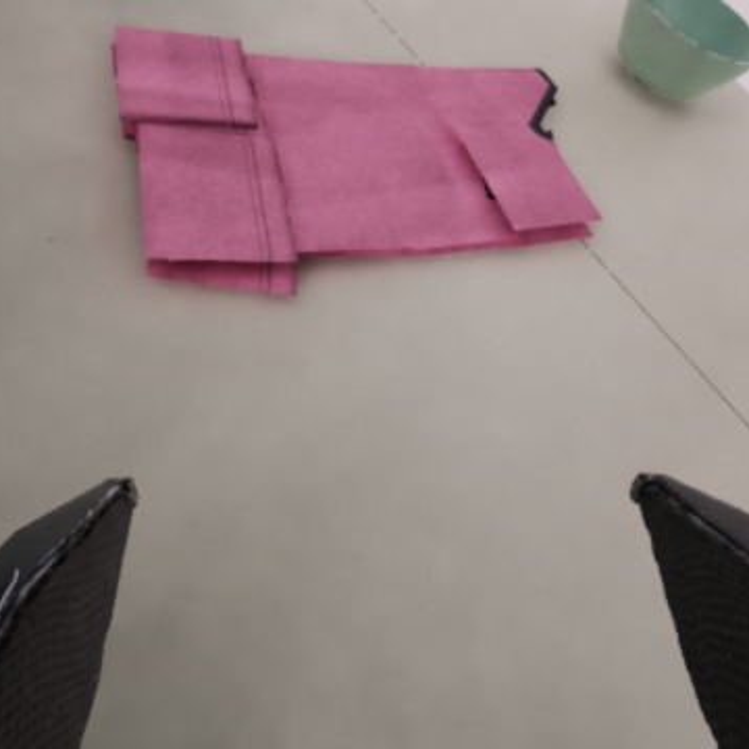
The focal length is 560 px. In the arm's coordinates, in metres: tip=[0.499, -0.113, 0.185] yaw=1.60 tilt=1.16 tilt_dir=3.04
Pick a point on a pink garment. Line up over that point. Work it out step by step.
Pink garment: pixel (211, 117)
Going straight down, the gripper lands at: (254, 602)
Error right in the picture ≈ -0.049 m
Error up in the picture ≈ 0.251 m
Picture right, in the arm's axes = (cos(yaw), sin(yaw)) = (cos(1.60), sin(1.60)) = (-0.029, 1.000)
Picture up, in the arm's axes = (-sin(yaw), cos(yaw)) = (-1.000, -0.029)
Move = error right × picture right + error up × picture up = -0.049 × (-0.029, 1.000) + 0.251 × (-1.000, -0.029) = (-0.250, -0.056) m
Target = tip + move = (0.499, -0.113) + (-0.250, -0.056) = (0.249, -0.169) m
Length of the move = √((-0.250)² + (-0.056)²) = 0.256 m
Lined up before the move (within 0.02 m)? 0.256 ≥ 0.02, so no
